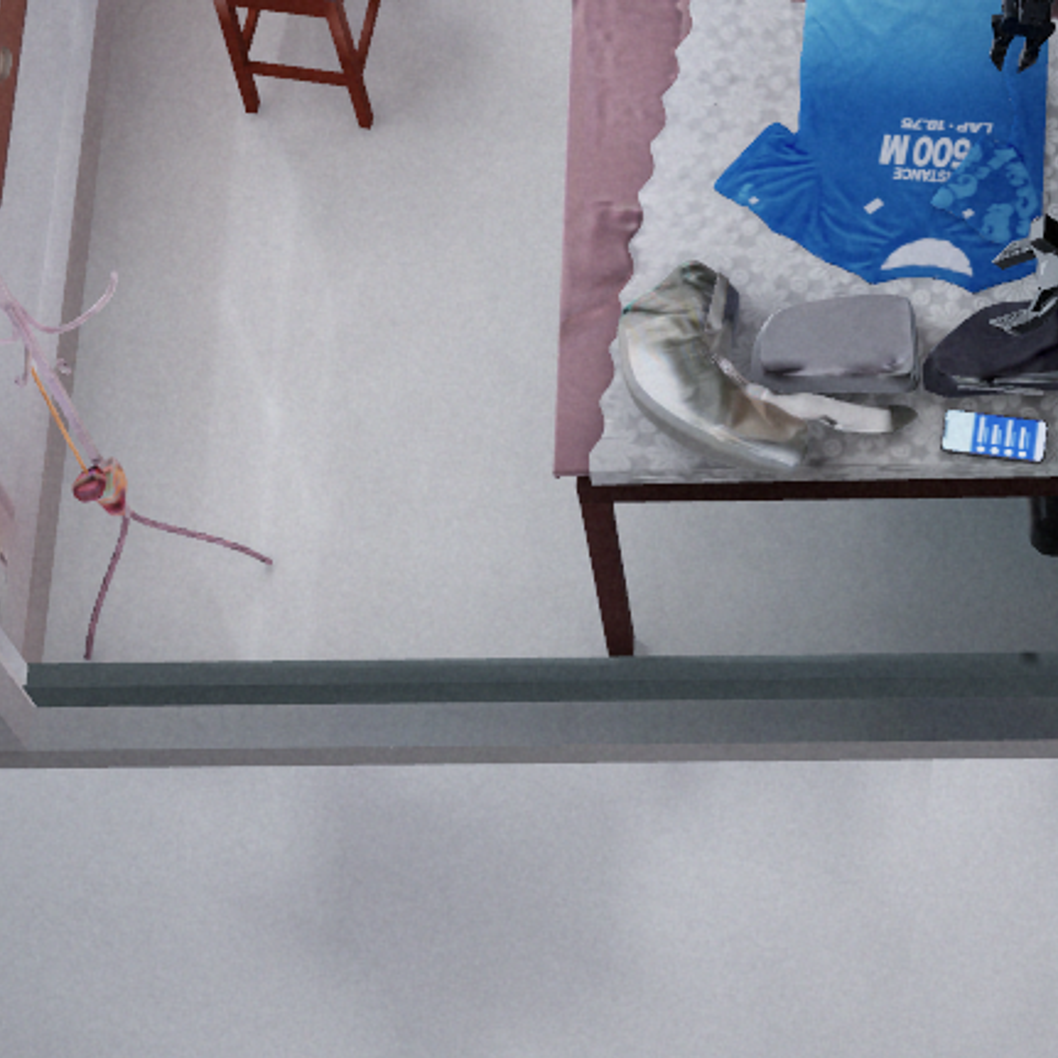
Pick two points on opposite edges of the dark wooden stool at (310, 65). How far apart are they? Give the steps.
Actual size ≈ 27.9 cm
Opposite edges: (230, 65), (365, 65)
Size in pixels = 365 − 230 = 135 px
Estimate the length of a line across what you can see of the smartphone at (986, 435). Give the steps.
Actual size ≈ 16.6 cm
Opposite edges: (942, 430), (1045, 442)
Size in pixels = √((1045 − 942)² + (442 − 430)²) = 104 px
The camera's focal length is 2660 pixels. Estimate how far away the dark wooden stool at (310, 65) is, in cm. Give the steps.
Depth = focal length × actual size / size in pixels = 2660 × 27.9 / 135 = 549.7 cm
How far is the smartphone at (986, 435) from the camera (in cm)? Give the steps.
Depth = focal length × actual size / size in pixels = 2660 × 16.6 / 104 = 424.6 cm
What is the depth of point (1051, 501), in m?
4.903
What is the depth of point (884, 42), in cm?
461.2
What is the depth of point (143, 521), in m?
4.980
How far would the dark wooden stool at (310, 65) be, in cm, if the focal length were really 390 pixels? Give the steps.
Depth = focal length × actual size / size in pixels = 390 × 27.9 / 135 = 80.6 cm
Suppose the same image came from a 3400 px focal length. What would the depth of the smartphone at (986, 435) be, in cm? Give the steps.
Depth = focal length × actual size / size in pixels = 3400 × 16.6 / 104 = 542.7 cm
